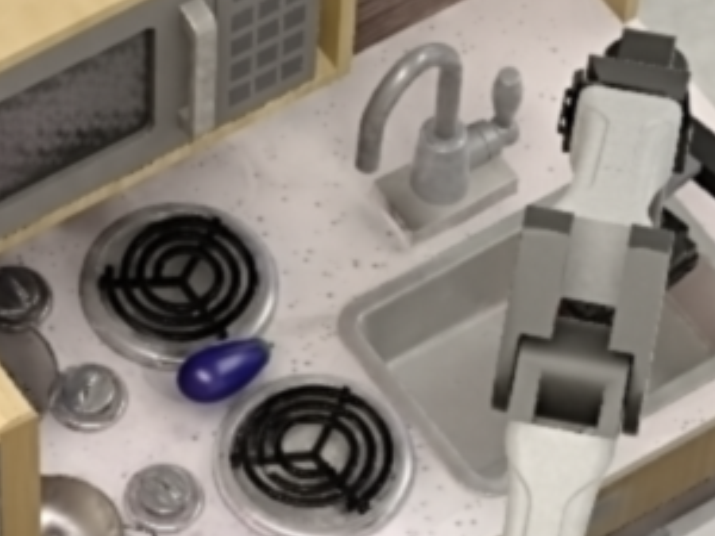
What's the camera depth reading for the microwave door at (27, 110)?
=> The camera is 309 cm from the microwave door at (27, 110).
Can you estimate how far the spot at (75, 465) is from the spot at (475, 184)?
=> I'd say 35 cm.
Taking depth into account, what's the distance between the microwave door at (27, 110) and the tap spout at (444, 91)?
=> Around 40 cm.
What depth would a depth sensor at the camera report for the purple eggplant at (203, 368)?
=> I'd estimate 336 cm.
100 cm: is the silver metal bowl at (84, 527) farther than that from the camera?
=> yes
